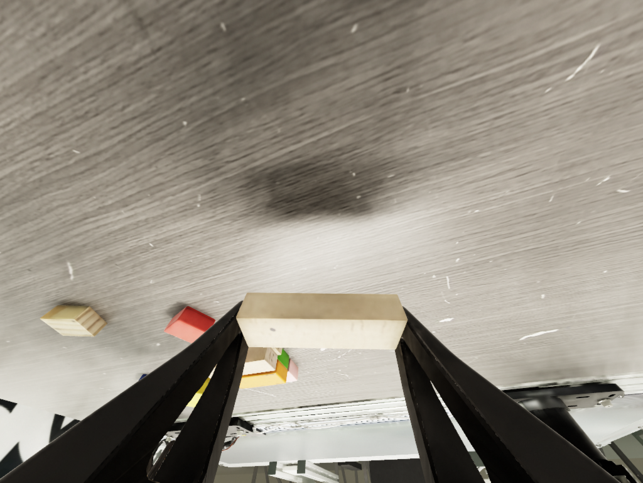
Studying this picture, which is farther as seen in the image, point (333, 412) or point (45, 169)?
point (333, 412)

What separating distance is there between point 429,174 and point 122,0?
15.5 cm

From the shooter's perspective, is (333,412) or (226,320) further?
(333,412)

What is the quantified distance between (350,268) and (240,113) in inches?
4.77

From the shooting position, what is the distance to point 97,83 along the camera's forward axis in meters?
0.09

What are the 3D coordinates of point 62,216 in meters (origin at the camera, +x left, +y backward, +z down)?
(0.173, -0.126, -0.017)

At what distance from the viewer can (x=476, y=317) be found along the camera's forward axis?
0.19 m

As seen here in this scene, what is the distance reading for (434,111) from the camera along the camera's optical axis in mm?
93

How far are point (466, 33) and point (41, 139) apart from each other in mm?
213

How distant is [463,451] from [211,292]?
0.18 m

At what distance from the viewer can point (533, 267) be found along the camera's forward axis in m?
0.15

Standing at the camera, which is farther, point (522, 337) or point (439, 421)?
point (522, 337)

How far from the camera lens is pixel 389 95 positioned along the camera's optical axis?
0.09 metres

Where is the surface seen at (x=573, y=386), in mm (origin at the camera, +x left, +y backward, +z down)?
(-381, -285, 219)

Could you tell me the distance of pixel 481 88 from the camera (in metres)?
0.09

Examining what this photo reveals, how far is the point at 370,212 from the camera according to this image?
123mm

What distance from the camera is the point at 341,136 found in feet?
0.33
